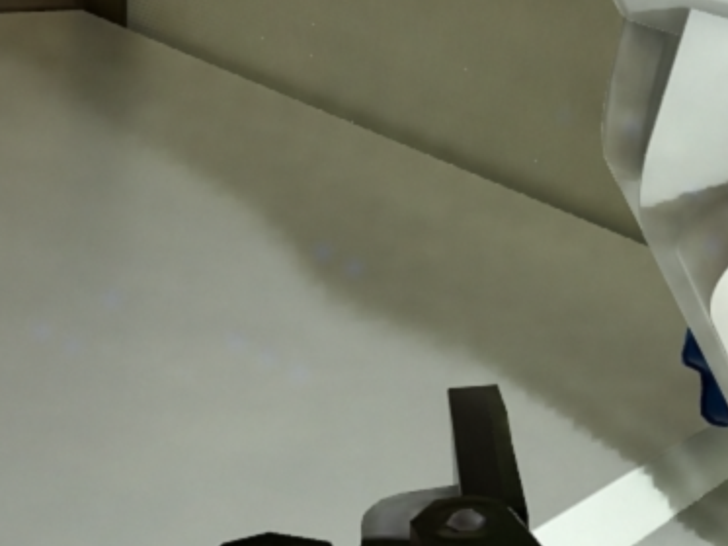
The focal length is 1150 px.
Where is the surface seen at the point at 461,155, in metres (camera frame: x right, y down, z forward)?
(0.104, -0.125, 1.216)

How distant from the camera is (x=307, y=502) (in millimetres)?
587

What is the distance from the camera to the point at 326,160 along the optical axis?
3.601 ft

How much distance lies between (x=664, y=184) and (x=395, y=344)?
47.1 centimetres

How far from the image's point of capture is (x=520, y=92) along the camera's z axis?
3.748ft

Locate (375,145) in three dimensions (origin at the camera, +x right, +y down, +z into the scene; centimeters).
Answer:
(1.2, -12.9, 116.4)

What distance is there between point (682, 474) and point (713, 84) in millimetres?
467

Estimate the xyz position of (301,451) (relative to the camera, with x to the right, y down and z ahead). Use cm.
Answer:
(-3.4, 9.7, 63.0)

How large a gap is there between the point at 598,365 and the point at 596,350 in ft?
0.08

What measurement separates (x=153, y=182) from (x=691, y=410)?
0.49 metres

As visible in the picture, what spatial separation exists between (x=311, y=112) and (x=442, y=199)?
26.4 centimetres

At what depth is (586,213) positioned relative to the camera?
111.7 cm

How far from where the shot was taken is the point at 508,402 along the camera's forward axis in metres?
0.71

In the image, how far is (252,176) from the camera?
1.03 m

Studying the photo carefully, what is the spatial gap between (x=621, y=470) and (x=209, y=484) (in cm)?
23.2

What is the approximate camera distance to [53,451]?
23.74 inches

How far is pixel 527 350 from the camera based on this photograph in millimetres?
778

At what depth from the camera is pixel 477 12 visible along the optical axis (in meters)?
1.16
